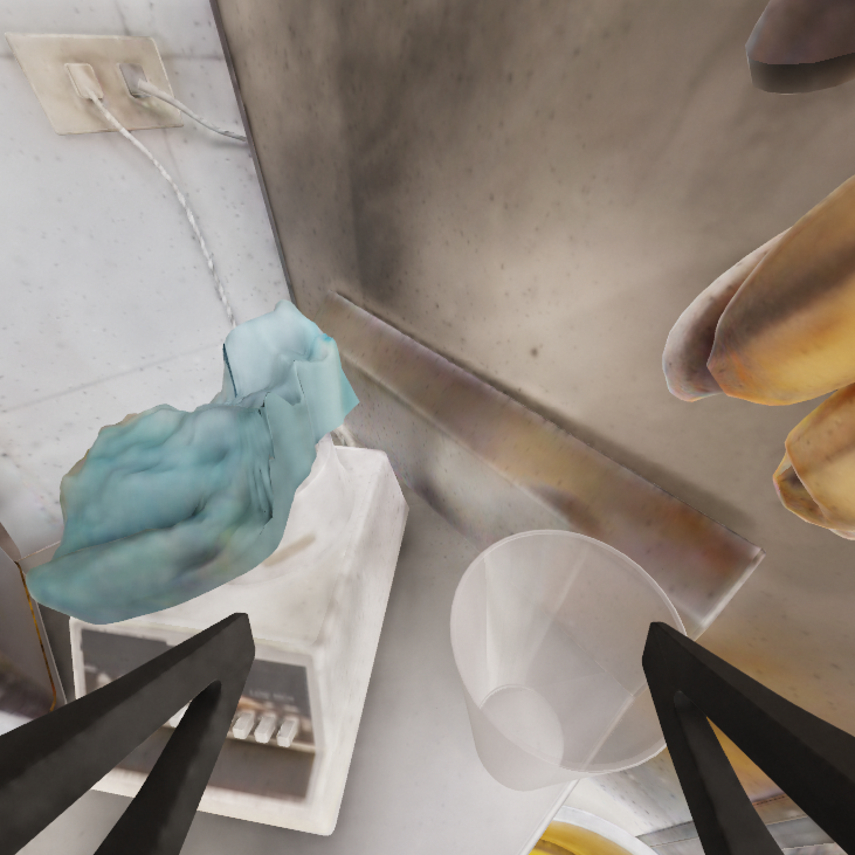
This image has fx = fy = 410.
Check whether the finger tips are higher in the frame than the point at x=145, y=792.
yes
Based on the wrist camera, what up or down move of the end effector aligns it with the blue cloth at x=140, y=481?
up by 0.8 centimeters
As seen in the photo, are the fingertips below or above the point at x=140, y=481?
below
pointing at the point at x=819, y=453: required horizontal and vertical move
right by 9.2 centimeters, up by 4.4 centimeters
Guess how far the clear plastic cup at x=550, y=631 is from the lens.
~24.3 centimeters
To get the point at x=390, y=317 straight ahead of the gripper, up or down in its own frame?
up
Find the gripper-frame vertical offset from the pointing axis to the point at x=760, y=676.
down by 14.4 centimeters
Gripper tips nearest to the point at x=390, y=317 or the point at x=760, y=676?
the point at x=760, y=676
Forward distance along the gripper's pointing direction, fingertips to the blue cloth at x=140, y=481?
~7.1 centimeters
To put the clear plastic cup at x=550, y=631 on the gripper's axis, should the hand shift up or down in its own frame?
down
